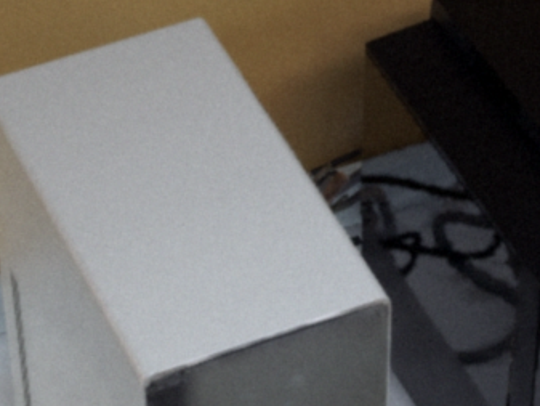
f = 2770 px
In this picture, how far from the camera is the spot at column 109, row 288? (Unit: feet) 6.0 feet
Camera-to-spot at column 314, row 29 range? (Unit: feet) 7.6 feet
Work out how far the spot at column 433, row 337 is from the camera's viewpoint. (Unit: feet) 7.2 feet
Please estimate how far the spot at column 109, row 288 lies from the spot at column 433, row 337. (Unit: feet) 1.4 feet
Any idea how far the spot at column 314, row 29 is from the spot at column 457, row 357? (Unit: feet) 1.1 feet
